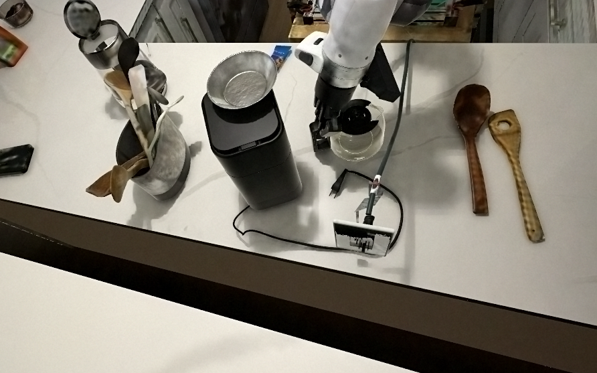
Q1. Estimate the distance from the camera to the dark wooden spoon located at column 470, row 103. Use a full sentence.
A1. The range from the camera to the dark wooden spoon located at column 470, row 103 is 83.7 centimeters.

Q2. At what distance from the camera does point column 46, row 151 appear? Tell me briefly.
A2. The scene depth at point column 46, row 151 is 101.0 centimeters.

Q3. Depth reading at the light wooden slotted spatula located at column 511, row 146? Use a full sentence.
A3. From the viewpoint of this photo, the light wooden slotted spatula located at column 511, row 146 is 80.2 centimeters away.

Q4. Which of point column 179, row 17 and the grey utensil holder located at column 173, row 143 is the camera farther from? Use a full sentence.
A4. In terms of distance to the camera, between point column 179, row 17 and the grey utensil holder located at column 173, row 143 the larger belongs to point column 179, row 17.

